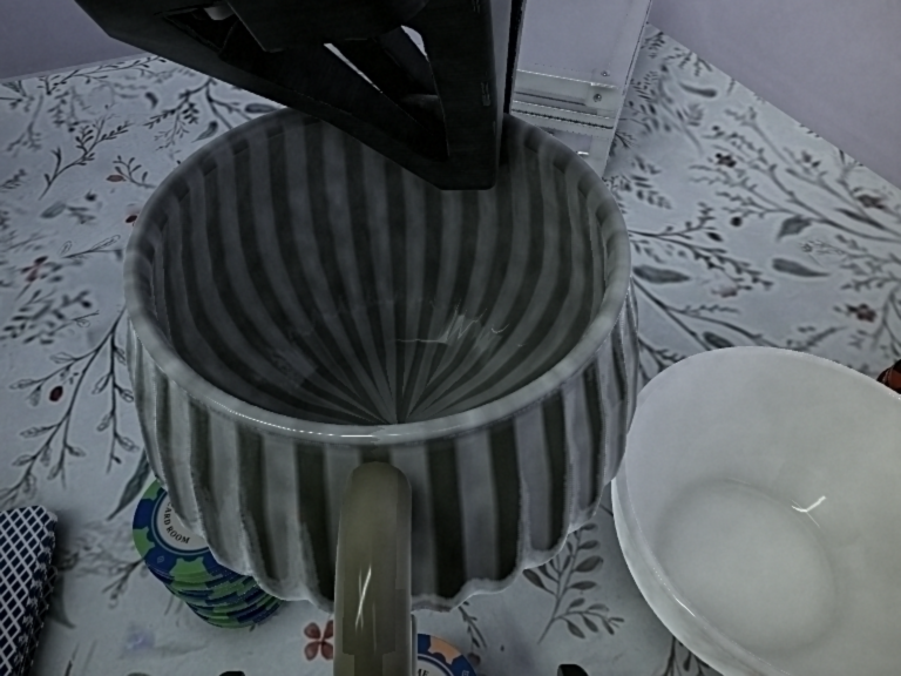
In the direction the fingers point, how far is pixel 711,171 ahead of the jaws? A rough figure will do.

Approximately 0.35 m

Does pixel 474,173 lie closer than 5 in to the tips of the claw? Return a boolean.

True

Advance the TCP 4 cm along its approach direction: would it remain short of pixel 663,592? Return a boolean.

True

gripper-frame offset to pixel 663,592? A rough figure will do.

Right: 0.07 m, down: 0.05 m and forward: 0.07 m

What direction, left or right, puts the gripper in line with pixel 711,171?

Right

